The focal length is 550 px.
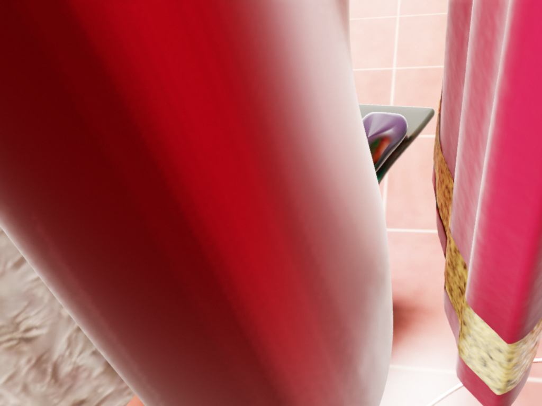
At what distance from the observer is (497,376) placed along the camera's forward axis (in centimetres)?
39.2

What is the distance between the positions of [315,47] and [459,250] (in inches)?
7.36

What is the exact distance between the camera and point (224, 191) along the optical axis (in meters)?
0.33

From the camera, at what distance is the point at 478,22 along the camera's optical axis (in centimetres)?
31.3

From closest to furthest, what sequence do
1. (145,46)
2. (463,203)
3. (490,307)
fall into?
(145,46) < (490,307) < (463,203)

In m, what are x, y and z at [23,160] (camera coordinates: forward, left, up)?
(0.307, 0.137, 0.024)

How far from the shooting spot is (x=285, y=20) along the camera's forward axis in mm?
340

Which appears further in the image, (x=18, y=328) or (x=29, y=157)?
(x=18, y=328)

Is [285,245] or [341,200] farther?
[341,200]

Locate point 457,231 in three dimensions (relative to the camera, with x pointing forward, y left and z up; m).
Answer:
(0.416, -0.140, -0.022)

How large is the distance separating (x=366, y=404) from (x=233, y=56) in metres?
0.43

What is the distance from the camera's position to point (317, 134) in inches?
15.76

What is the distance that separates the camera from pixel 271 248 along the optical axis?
0.37 m

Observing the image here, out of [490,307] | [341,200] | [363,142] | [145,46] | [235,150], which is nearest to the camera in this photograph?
[145,46]

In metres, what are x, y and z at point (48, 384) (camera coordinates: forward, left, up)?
(0.618, 0.248, -0.202)

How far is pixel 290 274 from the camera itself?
0.40m

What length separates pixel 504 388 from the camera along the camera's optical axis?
39.7cm

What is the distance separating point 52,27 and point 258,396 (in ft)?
1.13

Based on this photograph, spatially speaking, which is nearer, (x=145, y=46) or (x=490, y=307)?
(x=145, y=46)

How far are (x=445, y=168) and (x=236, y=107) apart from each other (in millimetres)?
256

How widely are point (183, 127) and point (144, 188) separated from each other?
4.7 centimetres

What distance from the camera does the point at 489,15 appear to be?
299 millimetres

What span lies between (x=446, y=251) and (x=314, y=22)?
21.1 centimetres
